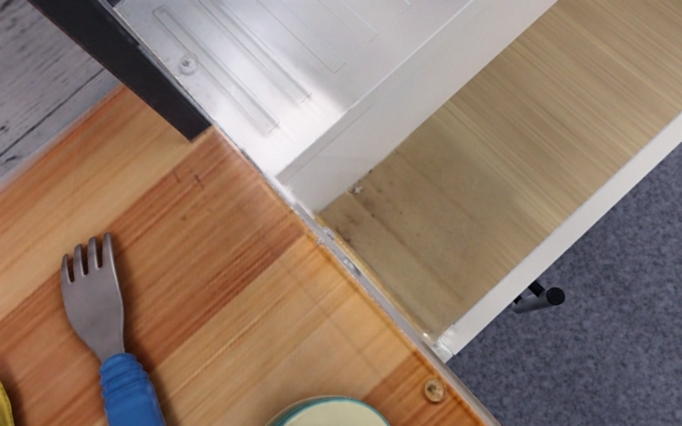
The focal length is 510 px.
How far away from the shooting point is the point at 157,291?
20.5 centimetres

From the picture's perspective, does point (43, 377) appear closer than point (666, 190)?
Yes

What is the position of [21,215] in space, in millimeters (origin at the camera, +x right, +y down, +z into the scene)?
(-139, 1, 222)

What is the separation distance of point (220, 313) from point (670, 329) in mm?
738

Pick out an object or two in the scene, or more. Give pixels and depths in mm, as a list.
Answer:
- light wood-grain panel (521,279): 299 mm

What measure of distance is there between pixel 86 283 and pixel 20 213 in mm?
53

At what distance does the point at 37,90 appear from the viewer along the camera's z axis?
206 mm

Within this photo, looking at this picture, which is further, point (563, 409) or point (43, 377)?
point (563, 409)

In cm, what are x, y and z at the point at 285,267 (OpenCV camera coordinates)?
(-2.2, 2.1, 20.0)

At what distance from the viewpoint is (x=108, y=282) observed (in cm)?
19.9

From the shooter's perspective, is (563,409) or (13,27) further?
(563,409)

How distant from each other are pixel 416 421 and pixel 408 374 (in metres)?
0.016

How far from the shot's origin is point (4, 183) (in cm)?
22.7

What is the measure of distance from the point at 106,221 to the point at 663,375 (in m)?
0.766

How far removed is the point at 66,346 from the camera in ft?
0.672

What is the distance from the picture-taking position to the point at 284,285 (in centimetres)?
19.8

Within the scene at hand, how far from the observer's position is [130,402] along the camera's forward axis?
0.610 ft

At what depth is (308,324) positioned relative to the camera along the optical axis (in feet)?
0.634
